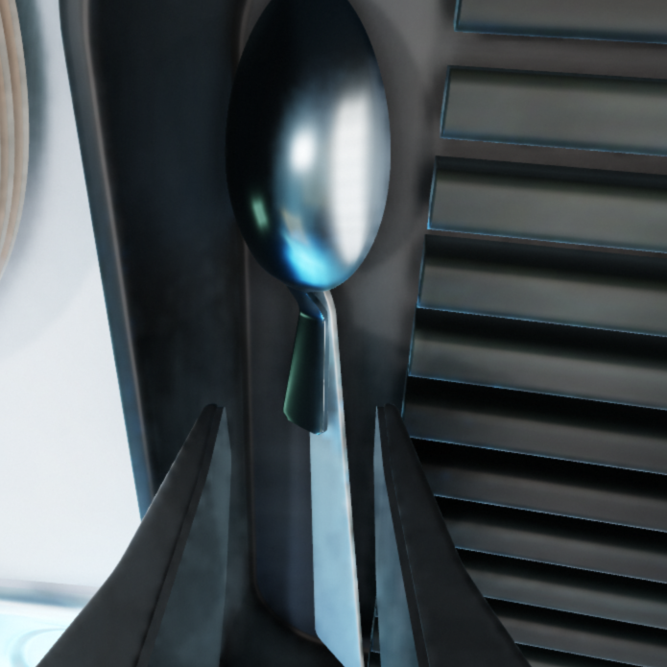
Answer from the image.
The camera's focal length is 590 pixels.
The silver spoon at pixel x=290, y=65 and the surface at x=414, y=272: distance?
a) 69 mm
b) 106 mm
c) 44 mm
c
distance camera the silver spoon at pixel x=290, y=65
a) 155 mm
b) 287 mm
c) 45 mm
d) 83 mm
d
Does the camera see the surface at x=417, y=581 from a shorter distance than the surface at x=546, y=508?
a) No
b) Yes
b
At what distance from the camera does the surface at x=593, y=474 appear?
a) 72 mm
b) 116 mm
b
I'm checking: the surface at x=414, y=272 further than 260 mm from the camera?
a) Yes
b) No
b
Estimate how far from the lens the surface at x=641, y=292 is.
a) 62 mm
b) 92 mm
b
